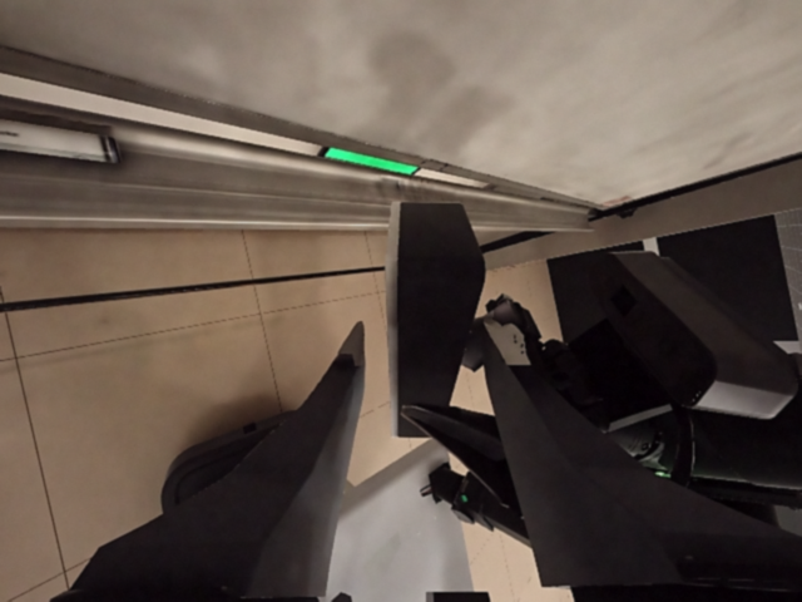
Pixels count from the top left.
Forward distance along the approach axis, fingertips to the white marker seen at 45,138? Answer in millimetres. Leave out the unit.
97
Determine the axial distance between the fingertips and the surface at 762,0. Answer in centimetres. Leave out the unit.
18.9
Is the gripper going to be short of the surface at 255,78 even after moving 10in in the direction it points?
No
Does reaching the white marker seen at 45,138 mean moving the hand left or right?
left
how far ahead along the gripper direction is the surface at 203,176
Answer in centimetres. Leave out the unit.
14.5
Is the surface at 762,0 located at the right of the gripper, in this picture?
Yes
